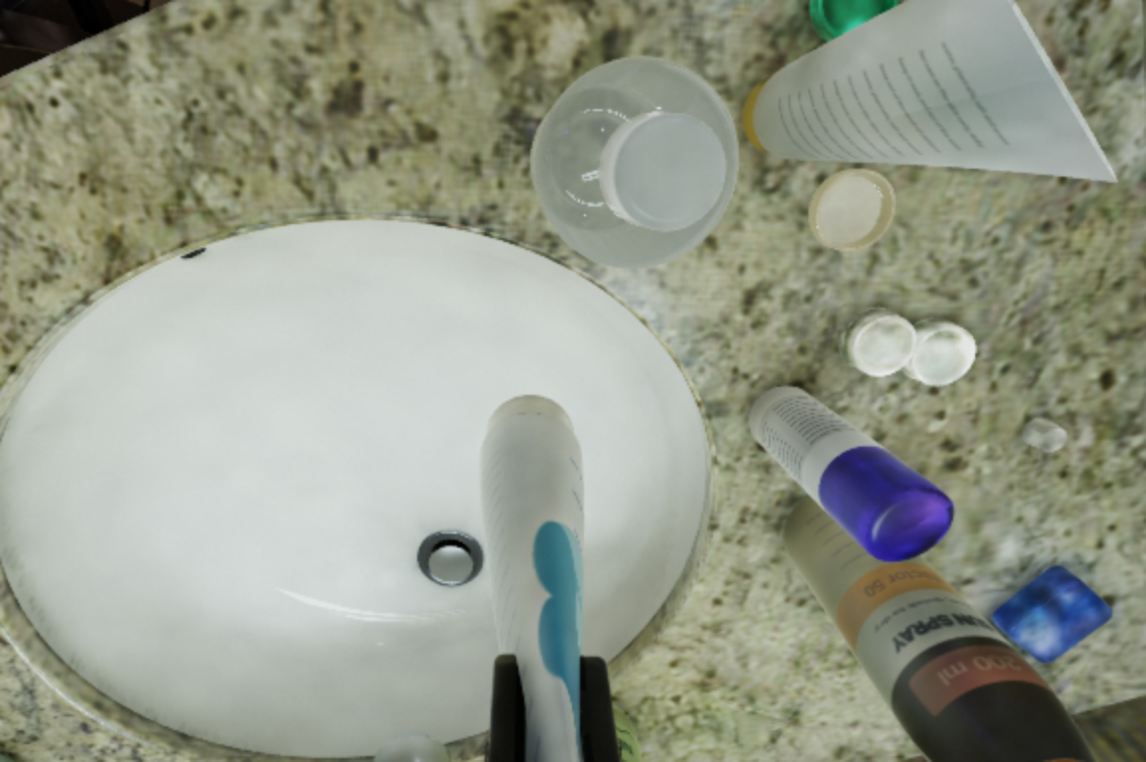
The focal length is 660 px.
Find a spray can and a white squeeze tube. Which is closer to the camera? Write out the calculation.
Spray can: pixel (974, 675), depth ≈ 23.3 cm
White squeeze tube: pixel (531, 594), depth ≈ 13.3 cm
Compare the depths: 13.3 < 23.3
Answer: white squeeze tube
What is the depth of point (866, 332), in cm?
32.7
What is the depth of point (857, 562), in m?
0.30
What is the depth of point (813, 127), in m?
0.23
